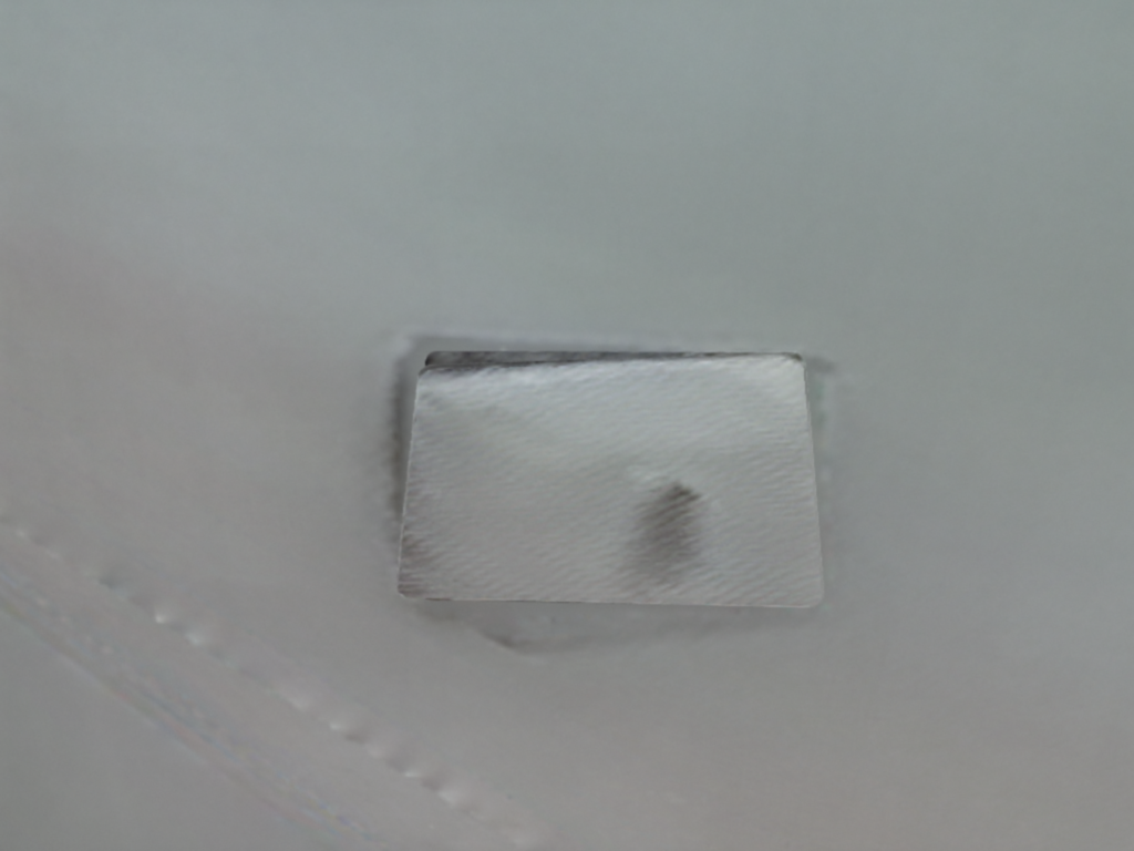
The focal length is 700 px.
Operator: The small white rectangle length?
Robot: About 113 mm, I think.
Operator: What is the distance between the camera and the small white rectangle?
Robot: Its depth is about 197 mm.
